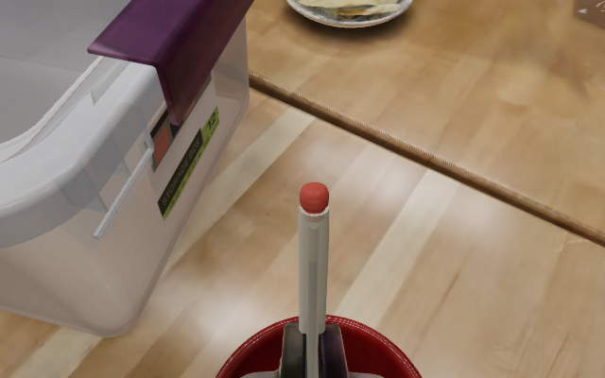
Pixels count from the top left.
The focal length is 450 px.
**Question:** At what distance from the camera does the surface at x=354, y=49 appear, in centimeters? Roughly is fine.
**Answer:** 45 centimeters.

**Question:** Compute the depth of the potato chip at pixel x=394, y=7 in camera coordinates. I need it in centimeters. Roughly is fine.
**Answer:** 46 centimeters.

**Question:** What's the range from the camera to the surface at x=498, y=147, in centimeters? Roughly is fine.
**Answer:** 37 centimeters.

